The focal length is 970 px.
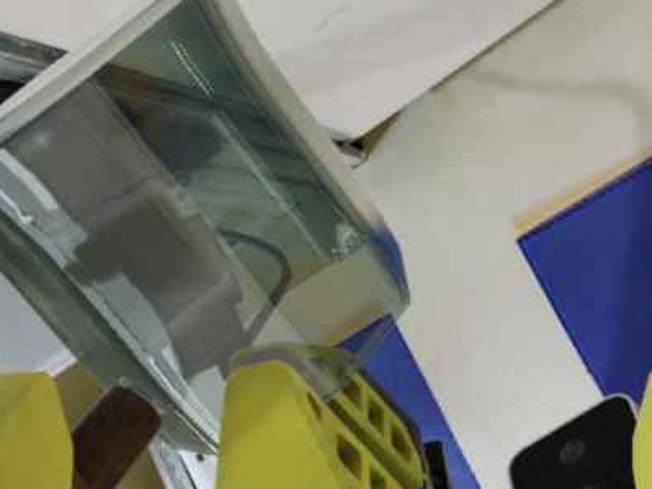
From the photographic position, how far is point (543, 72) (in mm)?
769

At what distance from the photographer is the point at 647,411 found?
9.5cm

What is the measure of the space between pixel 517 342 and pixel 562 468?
1.682ft

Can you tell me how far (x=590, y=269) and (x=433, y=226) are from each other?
0.438ft

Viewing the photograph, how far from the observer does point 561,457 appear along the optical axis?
10.56 inches

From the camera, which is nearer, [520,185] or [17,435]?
[17,435]

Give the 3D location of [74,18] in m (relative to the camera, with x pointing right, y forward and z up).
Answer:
(-0.117, 0.455, 0.105)

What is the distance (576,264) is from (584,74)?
0.15 m

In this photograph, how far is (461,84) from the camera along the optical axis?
2.621 feet

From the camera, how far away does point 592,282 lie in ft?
2.44

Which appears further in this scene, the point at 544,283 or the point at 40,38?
the point at 544,283

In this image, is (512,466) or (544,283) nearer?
(512,466)

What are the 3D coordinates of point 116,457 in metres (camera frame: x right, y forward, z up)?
(-0.049, 0.225, -0.050)

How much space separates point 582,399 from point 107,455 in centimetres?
58.2

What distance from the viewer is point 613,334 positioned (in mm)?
737

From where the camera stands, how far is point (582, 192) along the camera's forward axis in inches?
29.58

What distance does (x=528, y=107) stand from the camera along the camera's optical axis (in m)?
0.77

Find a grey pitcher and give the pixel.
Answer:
(149, 267)
